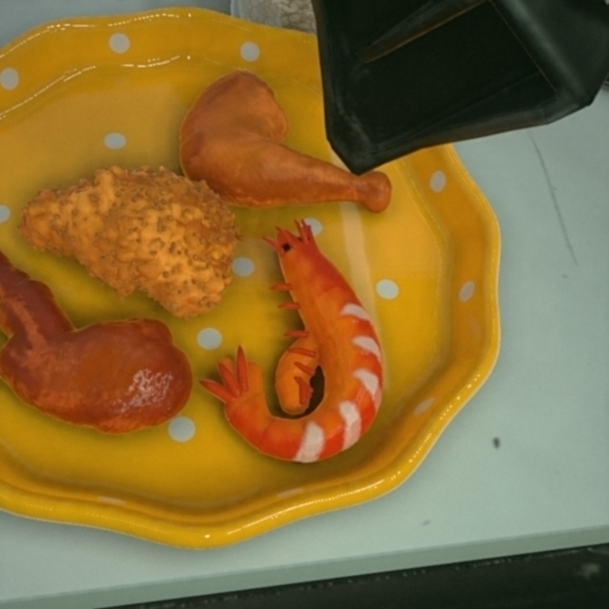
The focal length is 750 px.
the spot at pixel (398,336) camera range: 23.5 cm.
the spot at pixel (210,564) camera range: 20.0 cm.
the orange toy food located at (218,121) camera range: 24.7 cm.
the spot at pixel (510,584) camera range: 21.9 cm.
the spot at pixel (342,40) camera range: 15.9 cm.
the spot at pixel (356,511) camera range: 21.3 cm.
